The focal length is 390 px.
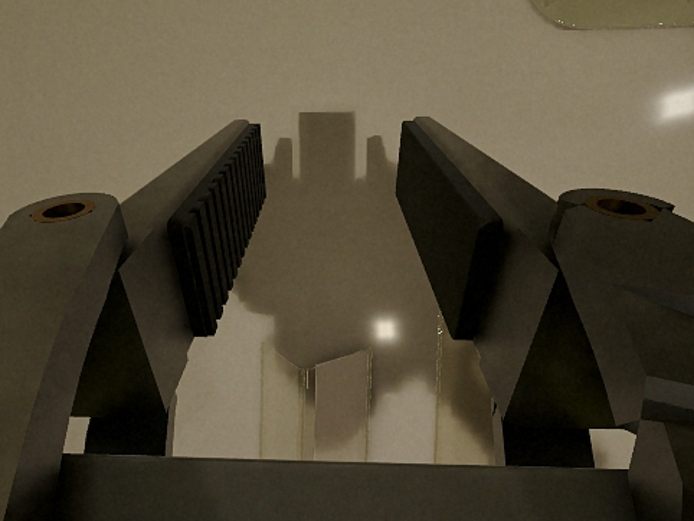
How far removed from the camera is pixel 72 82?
0.216m

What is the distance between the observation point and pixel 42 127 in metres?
0.217

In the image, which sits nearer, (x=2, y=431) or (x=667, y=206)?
(x=2, y=431)

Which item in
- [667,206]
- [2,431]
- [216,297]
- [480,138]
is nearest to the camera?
[2,431]

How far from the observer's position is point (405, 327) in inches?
8.46

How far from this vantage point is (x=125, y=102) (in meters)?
0.216

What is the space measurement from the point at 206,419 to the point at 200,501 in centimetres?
22.8

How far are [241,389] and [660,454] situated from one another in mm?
223

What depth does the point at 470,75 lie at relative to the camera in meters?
0.211

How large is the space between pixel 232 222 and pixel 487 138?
175 millimetres

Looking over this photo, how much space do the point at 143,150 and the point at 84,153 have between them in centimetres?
3.7

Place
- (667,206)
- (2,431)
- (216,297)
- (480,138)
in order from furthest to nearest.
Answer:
(480,138) → (216,297) → (667,206) → (2,431)

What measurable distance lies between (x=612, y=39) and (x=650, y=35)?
0.054 feet

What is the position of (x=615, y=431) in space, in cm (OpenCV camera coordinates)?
(13.6, 8.8, 21.3)

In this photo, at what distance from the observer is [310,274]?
0.707 feet

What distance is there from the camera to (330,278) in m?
0.215

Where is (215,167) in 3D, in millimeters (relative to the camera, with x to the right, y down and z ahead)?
(-24, -17, 69)

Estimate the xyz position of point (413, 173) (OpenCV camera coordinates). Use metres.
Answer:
(0.014, -0.019, 0.090)

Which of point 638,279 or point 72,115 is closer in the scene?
point 638,279

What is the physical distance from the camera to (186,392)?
8.61 inches

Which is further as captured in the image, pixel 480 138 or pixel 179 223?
pixel 480 138

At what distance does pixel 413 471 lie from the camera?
0.069ft

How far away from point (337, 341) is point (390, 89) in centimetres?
13.7
